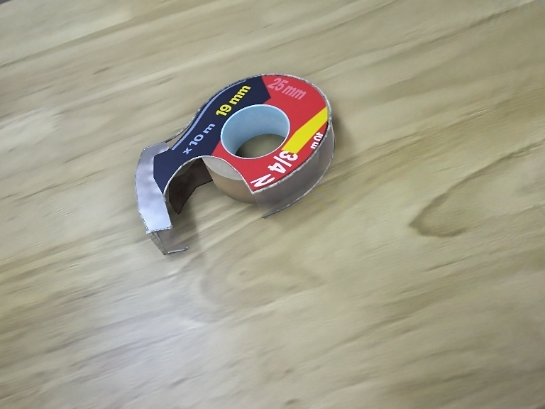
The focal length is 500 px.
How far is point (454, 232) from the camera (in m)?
0.184
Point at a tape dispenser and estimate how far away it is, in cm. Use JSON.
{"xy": [207, 132], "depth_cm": 21.1}
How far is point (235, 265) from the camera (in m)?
0.195
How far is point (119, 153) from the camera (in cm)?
24.0
